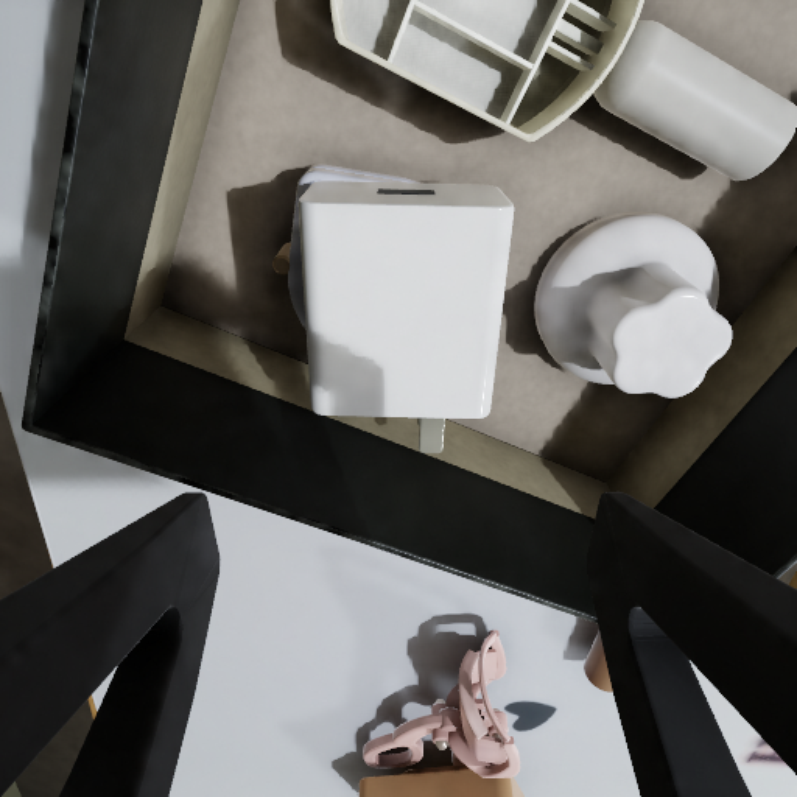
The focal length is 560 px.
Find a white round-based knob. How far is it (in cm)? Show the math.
Pixel: (639, 287)
Edges: (542, 272), (731, 330)
Span in pixels = √((731 − 542)² + (330 − 272)²) = 198 px
Physical span ≈ 4.9 cm
Distance = focal length × physical span / span in pixels = 560 × 4.9 / 198 = 13.9 cm
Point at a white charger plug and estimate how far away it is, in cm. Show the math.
Pixel: (402, 259)
Edges: (401, 417), (406, 182)
Span in pixels = √((406 − 401)² + (417 − 182)²) = 235 px
Physical span ≈ 5.3 cm
Distance = focal length × physical span / span in pixels = 560 × 5.3 / 235 = 12.6 cm
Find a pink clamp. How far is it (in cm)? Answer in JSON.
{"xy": [447, 727], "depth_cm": 23.8}
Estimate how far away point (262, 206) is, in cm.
15.4
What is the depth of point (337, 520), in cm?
12.5
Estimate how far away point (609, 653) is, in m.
0.074
